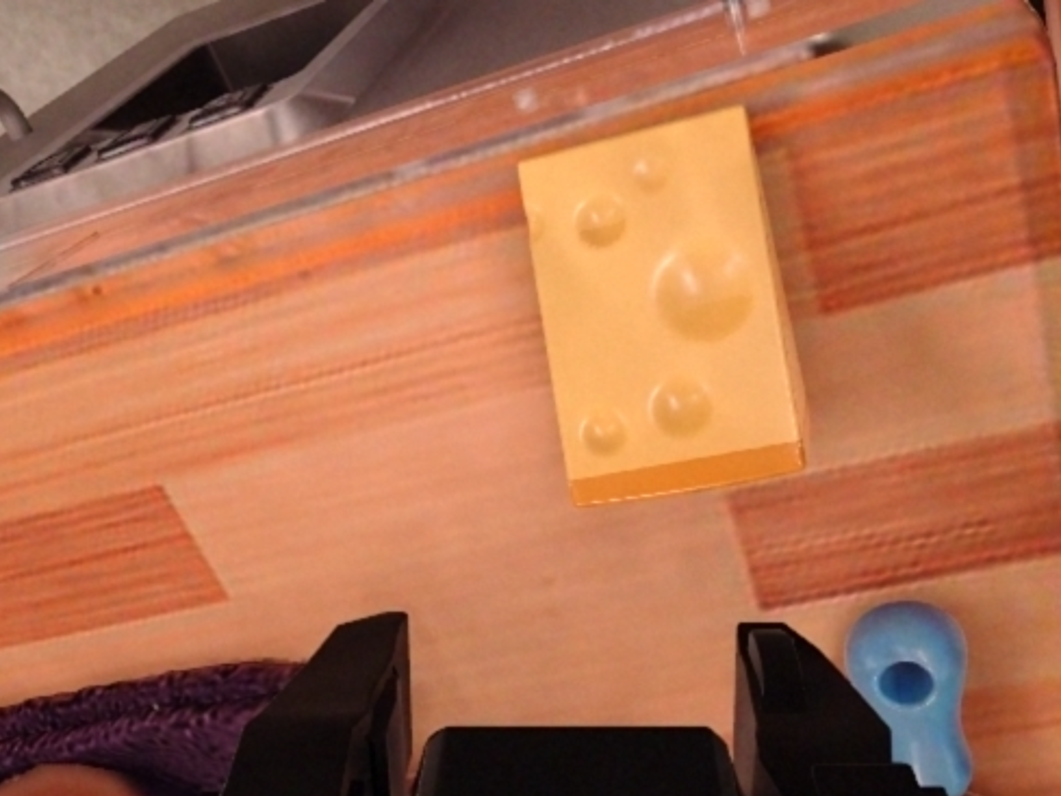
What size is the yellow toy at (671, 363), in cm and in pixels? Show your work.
Real span ≈ 5.9 cm
Edge pixels: (625, 132), (697, 491)
Apparent span = sqrt((697 - 625)^2 + (491 - 132)^2) = 366 px
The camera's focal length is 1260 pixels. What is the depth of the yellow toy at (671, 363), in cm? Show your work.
Depth = focal length * real span / apparent span = 1260 * 5.9 / 366 = 20.3 cm
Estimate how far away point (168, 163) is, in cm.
34.3
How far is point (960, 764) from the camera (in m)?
0.252
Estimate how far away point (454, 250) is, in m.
0.219
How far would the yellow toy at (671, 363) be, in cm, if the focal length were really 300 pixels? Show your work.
Depth = focal length * real span / apparent span = 300 * 5.9 / 366 = 4.8 cm
